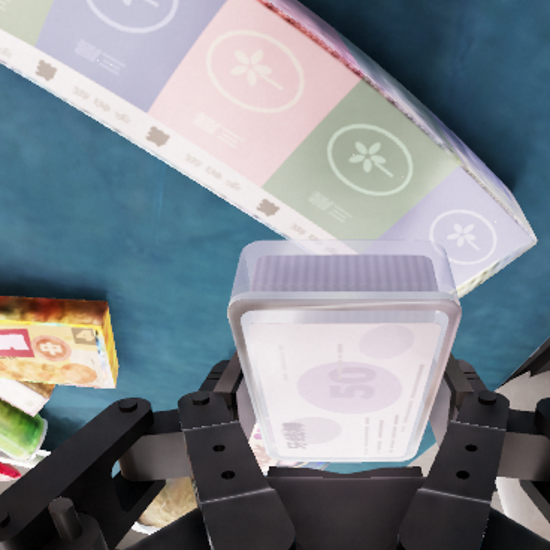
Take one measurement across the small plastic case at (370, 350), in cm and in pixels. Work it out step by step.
Physical size: about 5.7 cm
Opposite edges: (237, 350), (451, 350)
Size in the image = 451 - 237 = 214 px
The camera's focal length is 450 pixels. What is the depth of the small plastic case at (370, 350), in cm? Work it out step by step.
Distance = focal length * physical size / size in the image = 450 * 5.7 / 214 = 12.0 cm
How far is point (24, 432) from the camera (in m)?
0.378
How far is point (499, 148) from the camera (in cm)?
20.4
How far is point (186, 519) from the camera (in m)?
0.071
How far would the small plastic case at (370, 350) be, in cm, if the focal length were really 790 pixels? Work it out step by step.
Distance = focal length * physical size / size in the image = 790 * 5.7 / 214 = 21.0 cm
